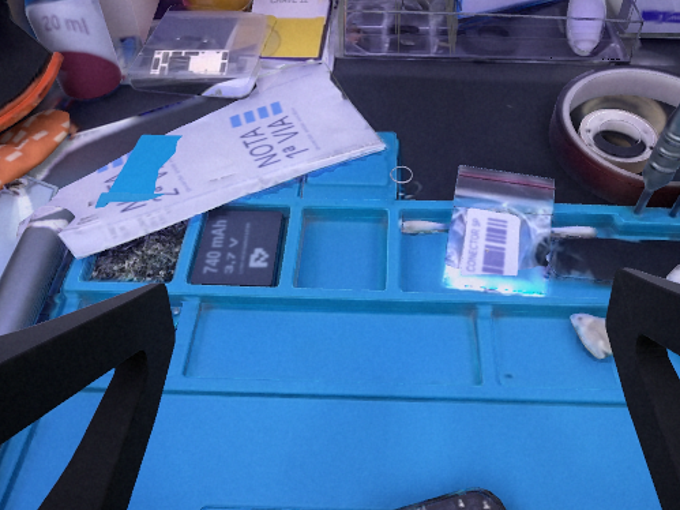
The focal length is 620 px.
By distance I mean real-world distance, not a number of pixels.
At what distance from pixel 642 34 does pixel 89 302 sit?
1.085ft

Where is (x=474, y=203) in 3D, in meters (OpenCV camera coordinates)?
(0.057, -0.022, 0.257)

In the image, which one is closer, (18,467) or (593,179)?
(18,467)

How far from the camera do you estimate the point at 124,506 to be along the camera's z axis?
0.361 feet

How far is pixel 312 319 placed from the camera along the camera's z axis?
24.0 cm

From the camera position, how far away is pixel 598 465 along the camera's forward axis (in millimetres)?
201

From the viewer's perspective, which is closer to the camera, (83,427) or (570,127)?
(83,427)

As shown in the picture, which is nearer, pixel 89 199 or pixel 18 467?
pixel 18 467

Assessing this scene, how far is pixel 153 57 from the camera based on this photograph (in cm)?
33.3

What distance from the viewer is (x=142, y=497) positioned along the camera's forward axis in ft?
0.668

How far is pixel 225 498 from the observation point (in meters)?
0.202

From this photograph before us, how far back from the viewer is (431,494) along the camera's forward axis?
199 millimetres

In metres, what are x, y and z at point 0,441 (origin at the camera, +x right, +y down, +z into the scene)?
(-0.040, 0.022, 0.077)

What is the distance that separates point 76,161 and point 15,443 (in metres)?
0.139

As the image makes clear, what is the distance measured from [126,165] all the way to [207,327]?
0.314ft

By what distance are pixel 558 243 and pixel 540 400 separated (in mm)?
73

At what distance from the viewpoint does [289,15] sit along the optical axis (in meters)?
0.358
